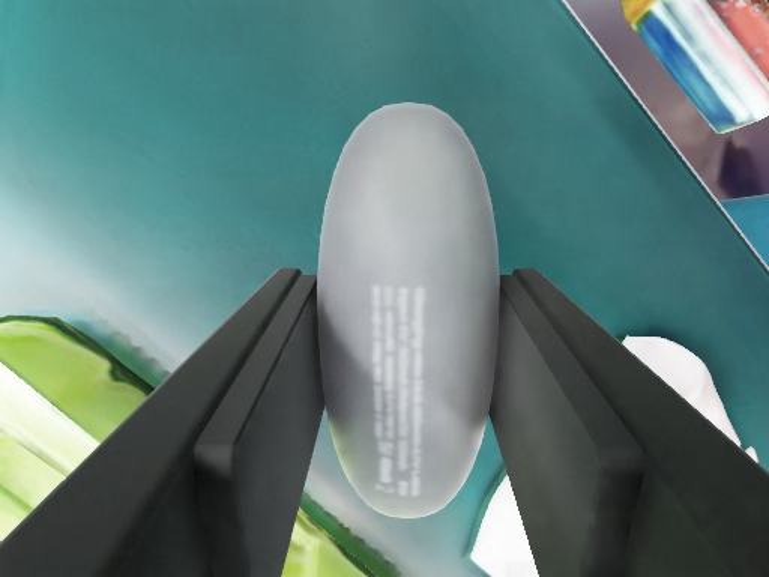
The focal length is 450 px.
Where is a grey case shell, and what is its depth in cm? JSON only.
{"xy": [406, 206], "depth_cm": 5.3}
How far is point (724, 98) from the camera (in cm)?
8.4
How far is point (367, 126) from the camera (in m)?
0.06
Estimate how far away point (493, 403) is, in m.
0.07
